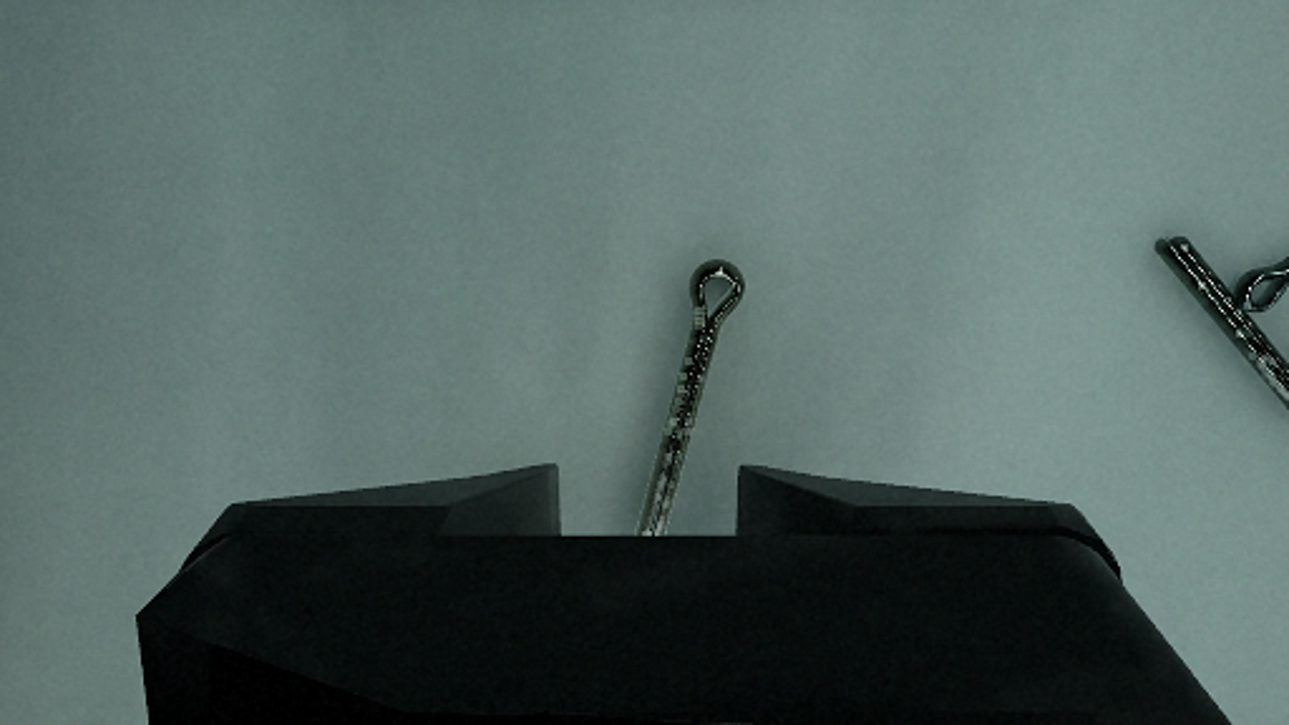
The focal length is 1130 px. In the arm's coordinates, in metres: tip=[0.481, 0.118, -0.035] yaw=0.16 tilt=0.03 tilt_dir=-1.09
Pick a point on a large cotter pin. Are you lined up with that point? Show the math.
Large cotter pin: pixel (665, 461)
Spot straight below the gripper: (646, 447)
Error right in the picture ≈ 0.003 m
Error up in the picture ≈ 0.000 m
Picture right, in the arm's axes = (cos(yaw), sin(yaw)) = (cos(0.16), sin(0.16)) = (0.987, 0.159)
Picture up, in the arm's axes = (-sin(yaw), cos(yaw)) = (-0.159, 0.987)
Move = error right · picture right + error up · picture up = 0.003 · (0.987, 0.159) + 0.000 · (-0.159, 0.987) = (0.003, 0.000) m
Goal = tip + move = (0.481, 0.118) + (0.003, 0.000) = (0.484, 0.118) m
Distance to move = √(0.003² + 0.000²) = 0.003 m
Lined up (within 0.02 m)? 0.003 < 0.02, so yes
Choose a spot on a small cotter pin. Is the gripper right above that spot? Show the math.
Small cotter pin: pixel (1275, 285)
Spot straight below the gripper: (646, 447)
Error right in the picture ≈ 0.097 m
Error up in the picture ≈ 0.027 m
Picture right, in the arm's axes = (cos(yaw), sin(yaw)) = (cos(0.16), sin(0.16)) = (0.987, 0.159)
Picture up, in the arm's axes = (-sin(yaw), cos(yaw)) = (-0.159, 0.987)
Move = error right · picture right + error up · picture up = 0.097 · (0.987, 0.159) + 0.027 · (-0.159, 0.987) = (0.091, 0.042) m
Goal = tip + move = (0.481, 0.118) + (0.091, 0.042) = (0.572, 0.160) m
Distance to move = √(0.091² + 0.042²) = 0.100 m
Lined up (within 0.02 m)? 0.100 ≥ 0.02, so no
